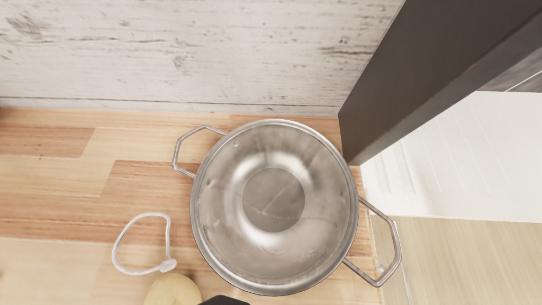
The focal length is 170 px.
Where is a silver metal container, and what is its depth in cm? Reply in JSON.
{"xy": [269, 205], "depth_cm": 12.3}
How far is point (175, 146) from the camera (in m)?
0.112
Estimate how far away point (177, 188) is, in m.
0.130
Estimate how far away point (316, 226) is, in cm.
11.2
